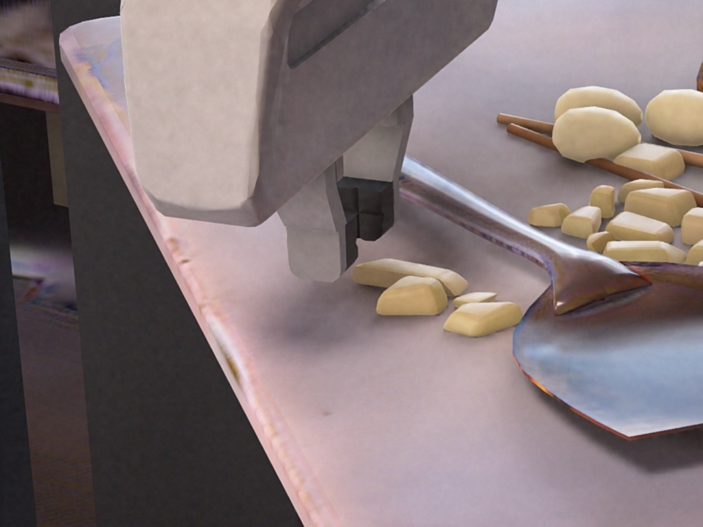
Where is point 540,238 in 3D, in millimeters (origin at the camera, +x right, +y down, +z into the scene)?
(60, -8, 816)

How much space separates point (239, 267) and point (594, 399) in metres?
0.164

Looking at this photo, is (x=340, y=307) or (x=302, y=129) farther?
(x=340, y=307)

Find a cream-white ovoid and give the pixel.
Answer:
(607, 126)

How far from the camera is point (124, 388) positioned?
5.660 feet

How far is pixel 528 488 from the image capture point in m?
0.700

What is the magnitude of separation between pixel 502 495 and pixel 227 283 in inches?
6.61

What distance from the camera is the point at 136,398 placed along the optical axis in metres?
1.727

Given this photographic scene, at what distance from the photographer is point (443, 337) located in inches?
31.09

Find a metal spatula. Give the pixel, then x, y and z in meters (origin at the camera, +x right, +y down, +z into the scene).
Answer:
(570, 345), at (0.065, 0.025, 0.775)

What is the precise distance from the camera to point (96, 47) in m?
1.055

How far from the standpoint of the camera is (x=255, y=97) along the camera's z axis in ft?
2.306

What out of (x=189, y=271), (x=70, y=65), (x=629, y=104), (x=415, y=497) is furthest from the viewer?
(x=70, y=65)

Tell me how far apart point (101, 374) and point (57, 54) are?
0.225 m

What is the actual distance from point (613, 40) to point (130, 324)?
72.6 centimetres

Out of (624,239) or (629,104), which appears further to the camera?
(629,104)

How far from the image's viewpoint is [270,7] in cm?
69.8

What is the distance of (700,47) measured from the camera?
1025mm

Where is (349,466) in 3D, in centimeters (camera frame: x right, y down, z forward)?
(0.0, 5.6, 71.6)
